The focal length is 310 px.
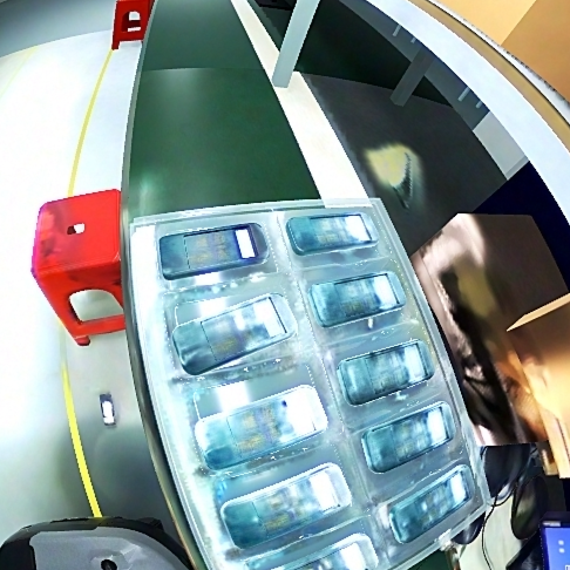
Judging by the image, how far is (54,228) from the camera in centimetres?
76.8

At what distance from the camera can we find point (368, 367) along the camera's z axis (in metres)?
0.326

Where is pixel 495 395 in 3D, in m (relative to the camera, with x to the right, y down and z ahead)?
(0.347, 0.185, 0.411)

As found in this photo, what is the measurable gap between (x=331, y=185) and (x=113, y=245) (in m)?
0.618

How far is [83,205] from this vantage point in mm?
823

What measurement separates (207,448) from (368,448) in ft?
0.536

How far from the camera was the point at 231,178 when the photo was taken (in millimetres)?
580

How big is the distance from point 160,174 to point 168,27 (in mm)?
839

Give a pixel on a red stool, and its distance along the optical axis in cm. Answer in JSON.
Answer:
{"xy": [99, 257], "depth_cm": 76.9}

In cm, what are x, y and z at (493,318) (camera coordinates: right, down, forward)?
(32.5, 5.2, 40.9)

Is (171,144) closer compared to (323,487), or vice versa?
(323,487)

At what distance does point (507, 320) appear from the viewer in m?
0.384

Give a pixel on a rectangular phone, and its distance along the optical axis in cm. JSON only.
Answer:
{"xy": [214, 332], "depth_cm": 30.3}

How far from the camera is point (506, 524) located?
382 mm

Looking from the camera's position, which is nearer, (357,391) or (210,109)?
(357,391)

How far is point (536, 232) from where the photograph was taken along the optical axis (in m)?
0.521

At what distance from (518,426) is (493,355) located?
5.13 inches

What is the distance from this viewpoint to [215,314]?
30.8cm

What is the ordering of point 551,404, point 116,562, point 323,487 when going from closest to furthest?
1. point 323,487
2. point 551,404
3. point 116,562
